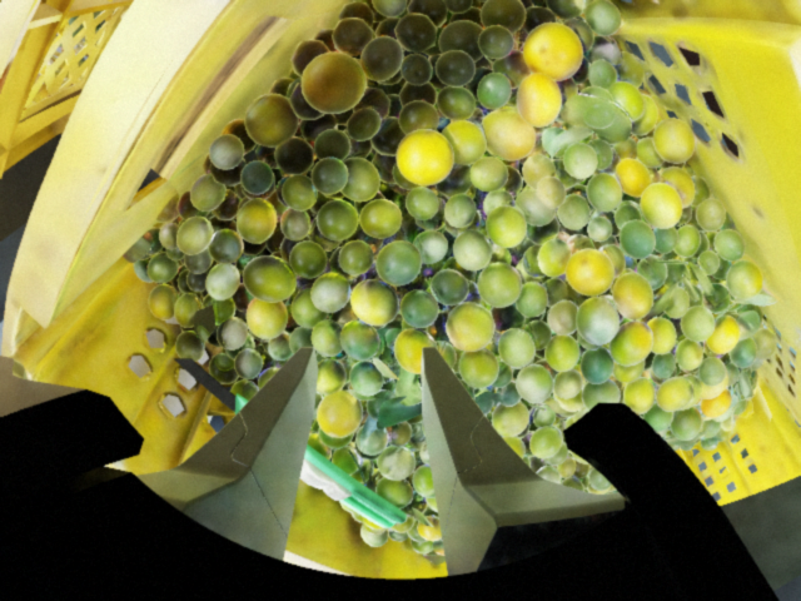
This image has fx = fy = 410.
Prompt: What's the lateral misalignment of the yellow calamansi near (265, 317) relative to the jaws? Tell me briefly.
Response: Looks like 7 cm left.

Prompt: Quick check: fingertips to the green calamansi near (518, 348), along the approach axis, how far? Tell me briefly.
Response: About 6 cm, forward only.

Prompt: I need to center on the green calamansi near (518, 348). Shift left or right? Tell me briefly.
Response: Hmm, right.

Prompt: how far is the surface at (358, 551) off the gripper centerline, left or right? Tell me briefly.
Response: Approximately 2 cm left.

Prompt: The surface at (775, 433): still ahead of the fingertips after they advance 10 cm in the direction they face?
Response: No

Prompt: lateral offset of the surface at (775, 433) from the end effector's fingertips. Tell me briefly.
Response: 38 cm right, more or less.

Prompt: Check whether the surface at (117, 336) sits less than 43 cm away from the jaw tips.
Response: Yes

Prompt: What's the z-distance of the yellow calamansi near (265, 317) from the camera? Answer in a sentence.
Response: The depth is 22 cm.

